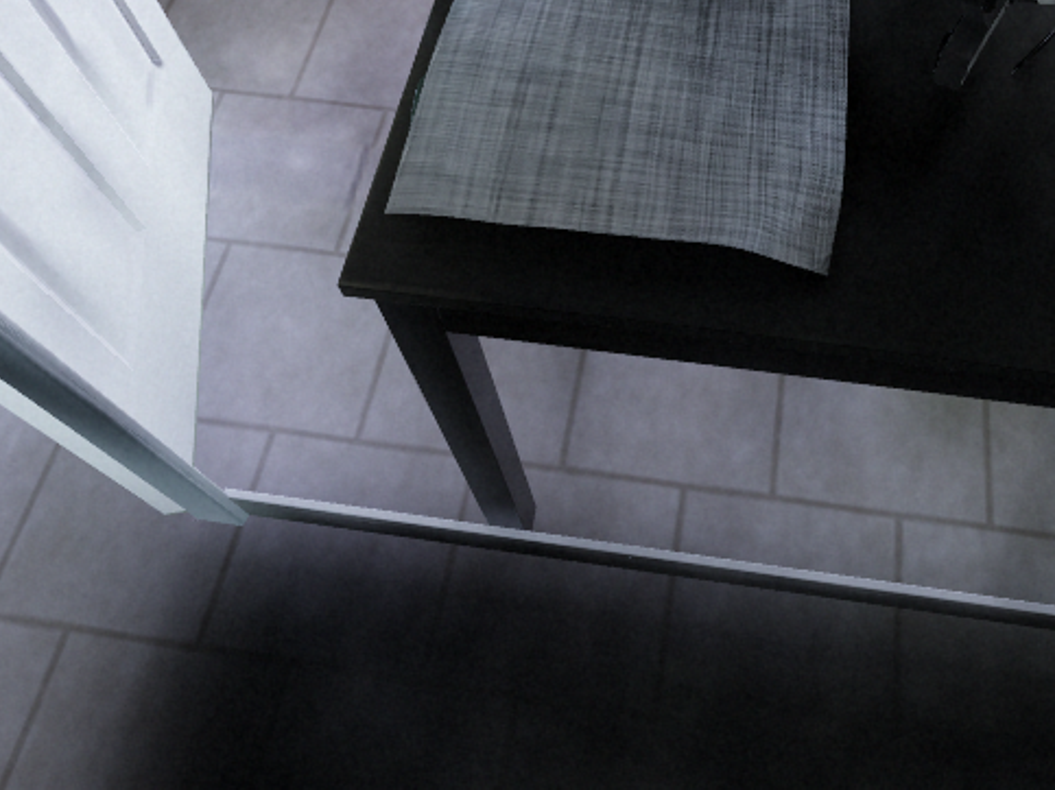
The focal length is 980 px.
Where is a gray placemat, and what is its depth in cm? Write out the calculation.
Position in the image: (520, 77)
Edges: (441, 28), (847, 85)
Span in the image = sqrt((847 - 441)^2 + (85 - 28)^2) = 410 px
Real span ≈ 33.4 cm
Depth = focal length * real span / span in the image = 980 * 33.4 / 410 = 79.8 cm
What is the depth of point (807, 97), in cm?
78.3
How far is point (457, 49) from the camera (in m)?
0.78
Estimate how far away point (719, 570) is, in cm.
127.5
